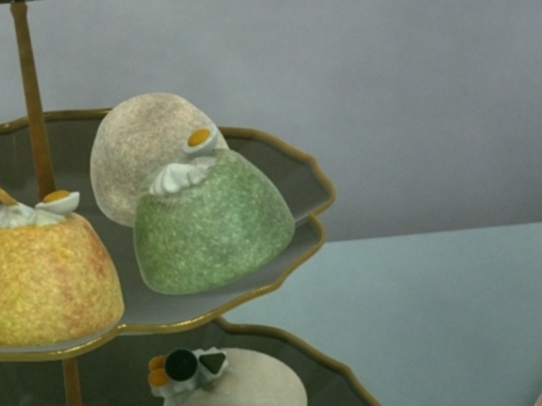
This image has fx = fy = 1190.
Prompt: For my lab report, what is the width of the green cake at pixel x=210, y=241? I need it in meters.
Response: 0.055 metres.

Prompt: How far is the green cake at pixel x=210, y=241 from where the picture was taken? I need it in meters.
Response: 0.387 metres.

Prompt: Based on this photo, what's the distance between the yellow round cake at pixel x=49, y=291 and the green cake at pixel x=210, y=241? I need it in meters.
Response: 0.059 metres.

